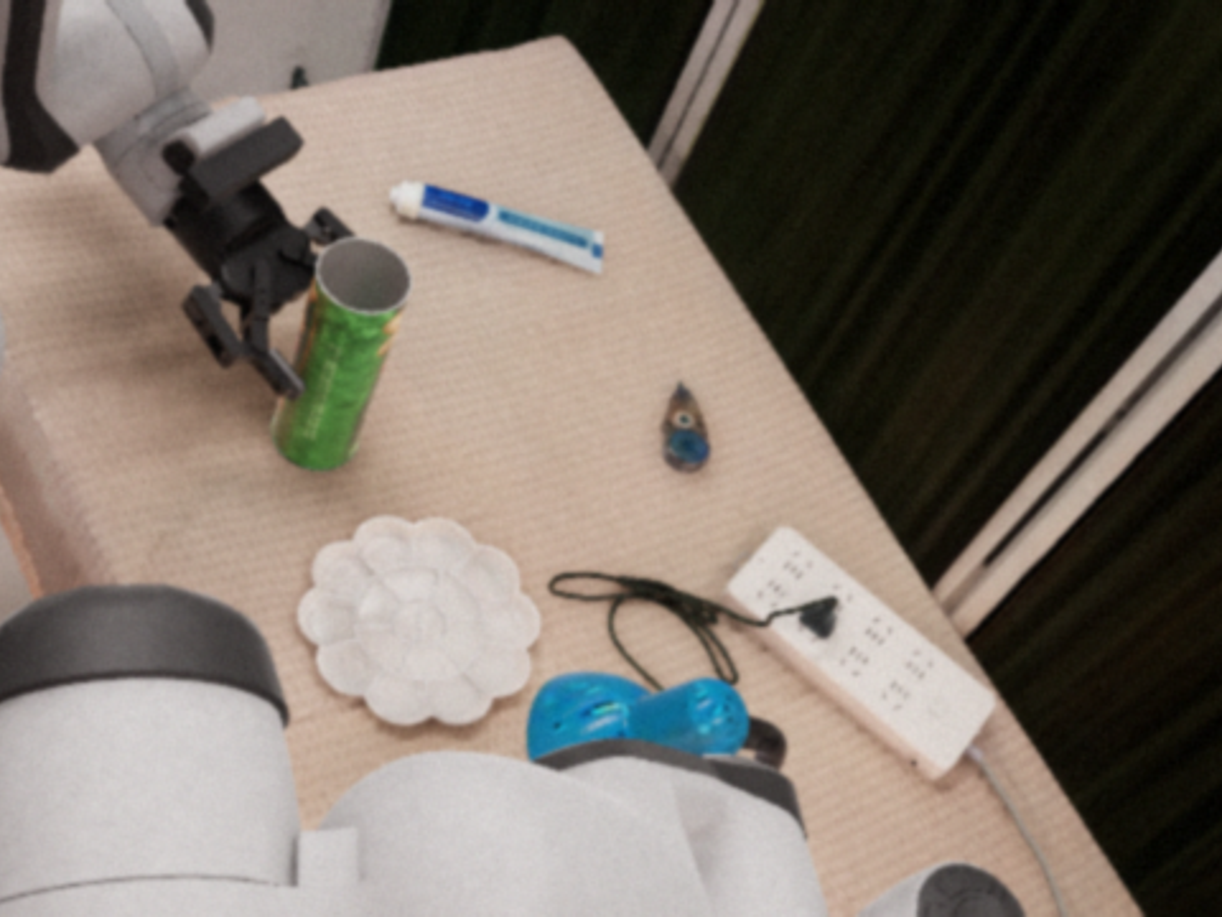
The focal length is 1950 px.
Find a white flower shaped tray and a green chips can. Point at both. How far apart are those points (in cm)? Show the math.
White flower shaped tray: pixel (428, 604), depth ≈ 147.0 cm
Green chips can: pixel (309, 424), depth ≈ 145.5 cm
Offset in the image plane ≈ 16.1 cm
Depth offset = 147.0 - 145.5 = 1.5 cm
Total distance = √(offset in the image plane² + depth offset²) = √(16.1² + 1.5²) = 16.2 cm
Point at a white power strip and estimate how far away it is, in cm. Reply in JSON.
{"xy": [874, 640], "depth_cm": 156.6}
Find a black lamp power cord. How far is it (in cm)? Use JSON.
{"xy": [645, 584], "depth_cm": 154.5}
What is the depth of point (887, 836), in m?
1.505
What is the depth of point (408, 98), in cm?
174.6
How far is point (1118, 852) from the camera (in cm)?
187.2
